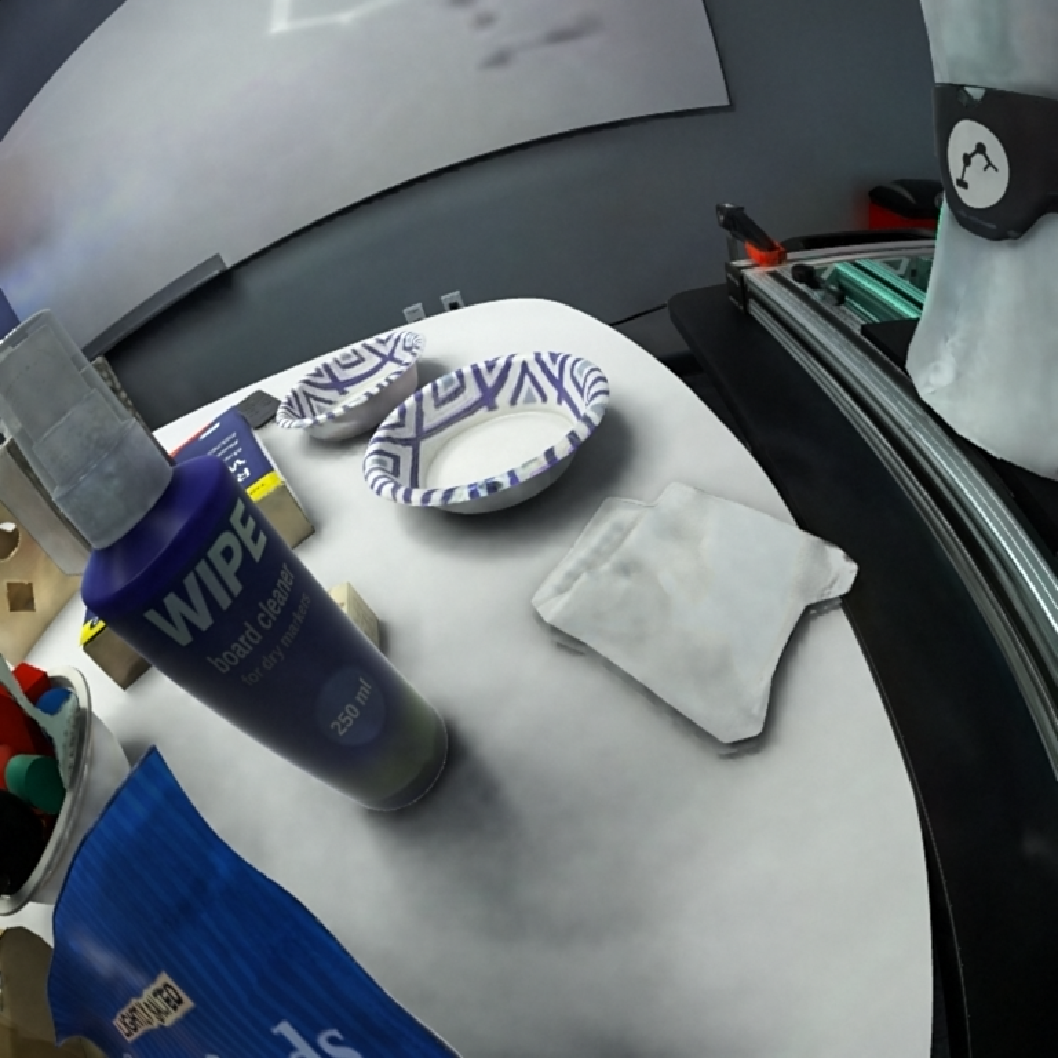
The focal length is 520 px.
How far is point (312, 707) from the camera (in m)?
0.127
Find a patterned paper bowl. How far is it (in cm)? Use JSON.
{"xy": [499, 412], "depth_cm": 34.9}
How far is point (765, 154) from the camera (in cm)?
118.7
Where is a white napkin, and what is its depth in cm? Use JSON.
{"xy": [719, 586], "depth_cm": 19.6}
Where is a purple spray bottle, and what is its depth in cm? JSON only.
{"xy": [378, 750], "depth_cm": 15.0}
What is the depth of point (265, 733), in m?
0.124
